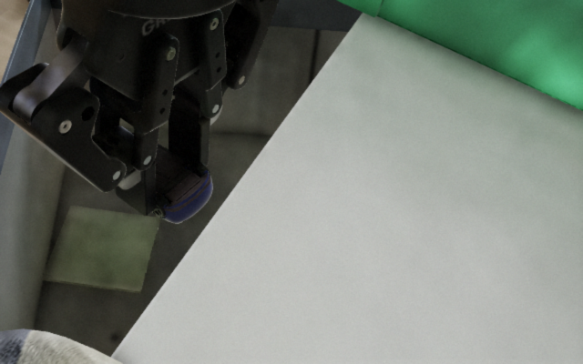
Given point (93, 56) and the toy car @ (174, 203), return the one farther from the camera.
the toy car @ (174, 203)
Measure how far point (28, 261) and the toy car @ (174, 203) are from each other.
~80 mm
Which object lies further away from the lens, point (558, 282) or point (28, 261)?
point (28, 261)
